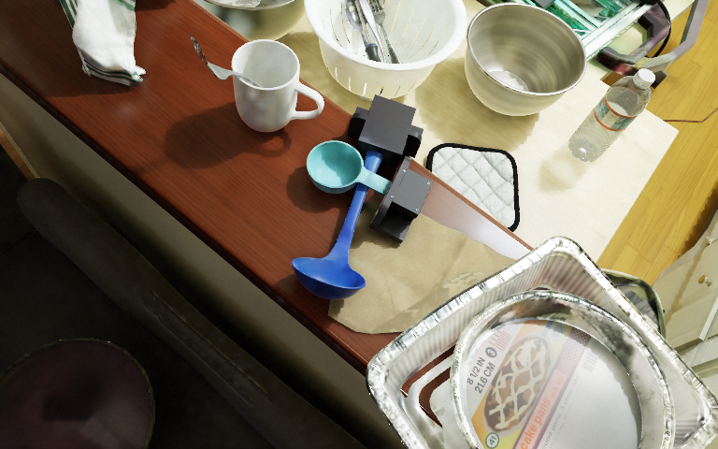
- the bowl at pixel (547, 53) vs the plastic water bottle at pixel (629, 106) nearer camera: The plastic water bottle
- measured distance the bowl at pixel (547, 53) to the fork at pixel (380, 19): 32.4 centimeters
- the white mug at pixel (276, 82) range from camera: 75.6 centimeters
